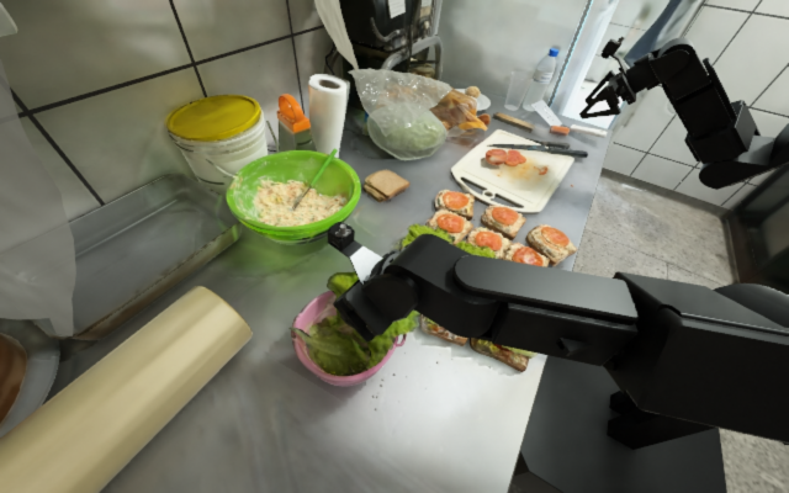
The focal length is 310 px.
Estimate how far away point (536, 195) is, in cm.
85.7
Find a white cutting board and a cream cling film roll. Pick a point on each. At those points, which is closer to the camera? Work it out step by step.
White cutting board: at (519, 186), depth ≈ 87.8 cm
Cream cling film roll: at (49, 452), depth ≈ 32.9 cm
Compare the depths: 32.9 < 87.8
Closer: cream cling film roll
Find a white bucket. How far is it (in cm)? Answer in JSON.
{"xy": [244, 147], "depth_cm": 66.1}
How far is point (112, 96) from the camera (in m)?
0.59
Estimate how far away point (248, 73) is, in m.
0.80
